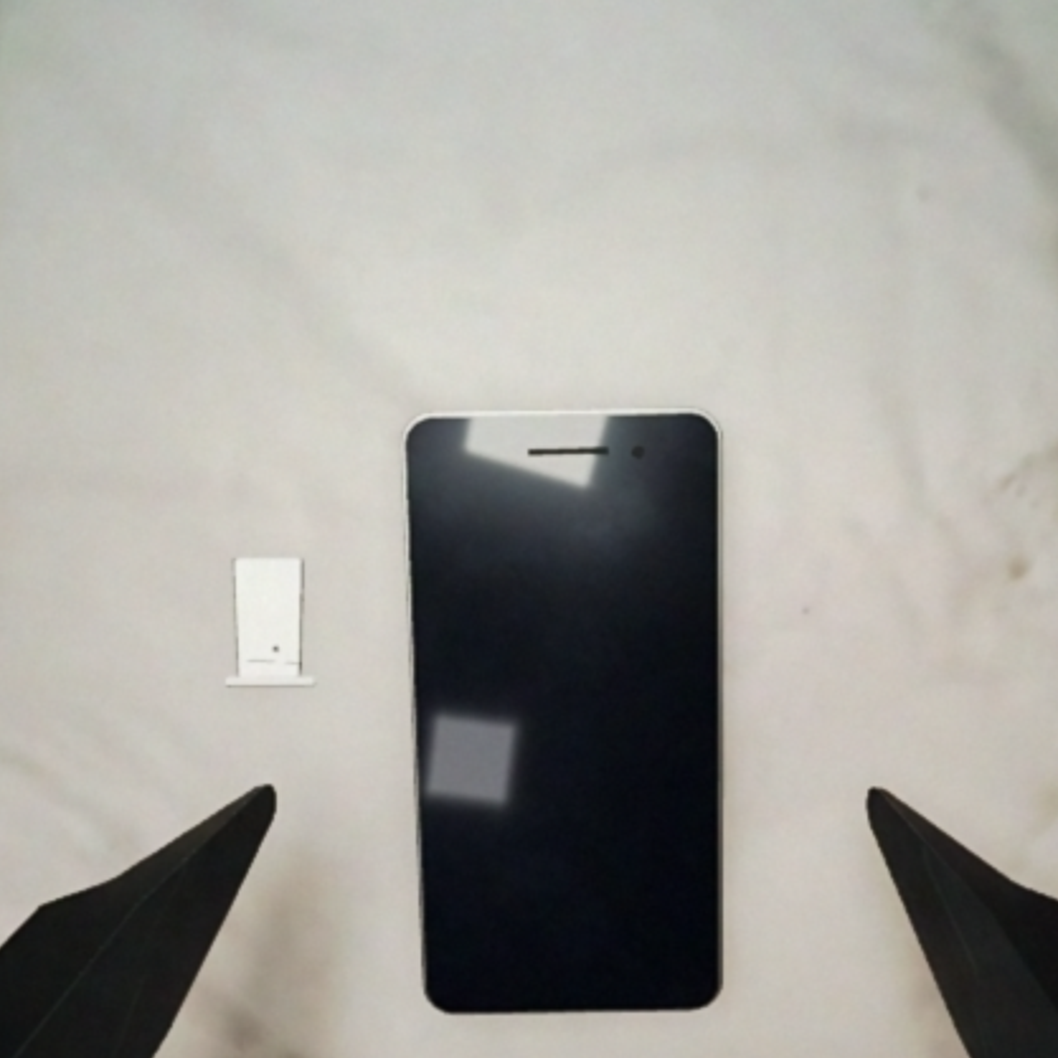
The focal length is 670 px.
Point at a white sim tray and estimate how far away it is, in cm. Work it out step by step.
Location: (267, 630)
Edges: (271, 558), (271, 686)
Size in pixels = 686 - 558 = 128 px
Actual size: about 3.2 cm
Depth = focal length * actual size / size in pixels = 670 * 3.2 / 128 = 16.8 cm
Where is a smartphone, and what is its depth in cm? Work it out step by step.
Location: (526, 739)
Edges: (561, 409), (561, 1014)
Size in pixels = 1014 - 409 = 605 px
Actual size: about 15.2 cm
Depth = focal length * actual size / size in pixels = 670 * 15.2 / 605 = 16.8 cm
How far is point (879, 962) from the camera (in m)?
0.179
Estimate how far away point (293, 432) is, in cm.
16.6
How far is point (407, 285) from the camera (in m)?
0.163
